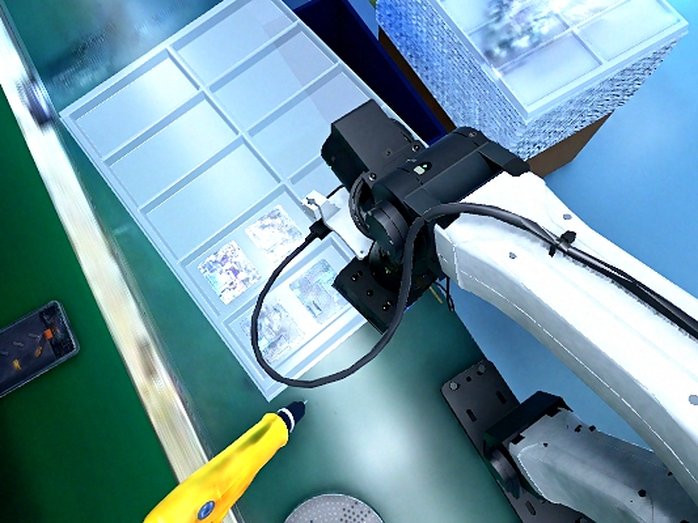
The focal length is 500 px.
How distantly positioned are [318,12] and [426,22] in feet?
1.429

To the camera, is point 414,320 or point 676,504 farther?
point 414,320

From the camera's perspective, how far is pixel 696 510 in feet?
0.845

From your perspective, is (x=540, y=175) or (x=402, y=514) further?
(x=540, y=175)

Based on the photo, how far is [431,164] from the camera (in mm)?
295

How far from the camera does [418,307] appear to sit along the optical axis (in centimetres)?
63.2

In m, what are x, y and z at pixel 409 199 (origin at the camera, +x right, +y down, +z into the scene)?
(0.034, -0.035, 0.284)

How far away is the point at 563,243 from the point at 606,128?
160.5 cm

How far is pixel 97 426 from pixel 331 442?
0.946 ft

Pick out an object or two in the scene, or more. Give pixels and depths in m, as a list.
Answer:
- dark phone casing [47,335]: 0.629 m
- circuit board [276,243]: 0.652 m

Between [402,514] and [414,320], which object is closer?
[402,514]

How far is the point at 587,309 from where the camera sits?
22.1 cm

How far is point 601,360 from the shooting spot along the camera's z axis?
0.217 m

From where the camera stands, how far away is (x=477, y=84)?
1092 millimetres

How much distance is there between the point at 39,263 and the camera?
0.666 m

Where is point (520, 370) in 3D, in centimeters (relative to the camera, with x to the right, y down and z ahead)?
(47.1, 30.1, 140.9)

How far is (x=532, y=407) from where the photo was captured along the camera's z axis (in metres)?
0.460

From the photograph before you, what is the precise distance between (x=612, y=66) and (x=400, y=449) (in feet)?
2.846
